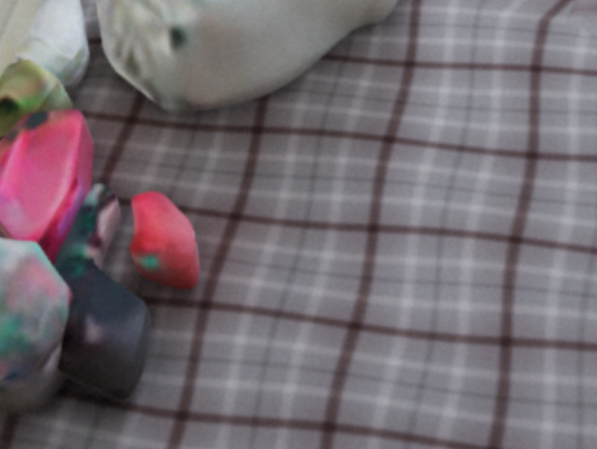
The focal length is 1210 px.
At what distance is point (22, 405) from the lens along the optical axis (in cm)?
59.2

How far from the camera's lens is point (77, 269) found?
0.628m

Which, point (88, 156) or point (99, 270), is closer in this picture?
point (99, 270)

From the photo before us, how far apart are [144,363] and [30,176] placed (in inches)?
4.77

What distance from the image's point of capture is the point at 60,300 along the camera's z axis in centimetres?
59.3

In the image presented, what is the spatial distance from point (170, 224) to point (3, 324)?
113 millimetres

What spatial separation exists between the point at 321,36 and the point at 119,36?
4.63 inches

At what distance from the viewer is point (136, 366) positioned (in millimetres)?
593

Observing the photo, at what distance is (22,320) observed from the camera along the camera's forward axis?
55.8 centimetres

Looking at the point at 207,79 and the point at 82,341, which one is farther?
the point at 207,79

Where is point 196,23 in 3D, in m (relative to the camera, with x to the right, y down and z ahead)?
(-0.056, -0.109, 0.671)

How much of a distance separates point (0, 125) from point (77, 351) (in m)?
0.166

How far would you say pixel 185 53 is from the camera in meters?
0.687

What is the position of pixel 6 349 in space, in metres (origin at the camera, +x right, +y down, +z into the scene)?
(-0.134, 0.058, 0.556)

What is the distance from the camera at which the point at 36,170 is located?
2.129 ft

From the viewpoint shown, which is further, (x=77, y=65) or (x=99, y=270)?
(x=77, y=65)

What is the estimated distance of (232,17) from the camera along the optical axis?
668 mm

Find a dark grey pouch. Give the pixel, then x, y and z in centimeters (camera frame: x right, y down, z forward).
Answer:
(101, 320), at (-9.7, 4.7, 59.6)

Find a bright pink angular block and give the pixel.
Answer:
(50, 150)
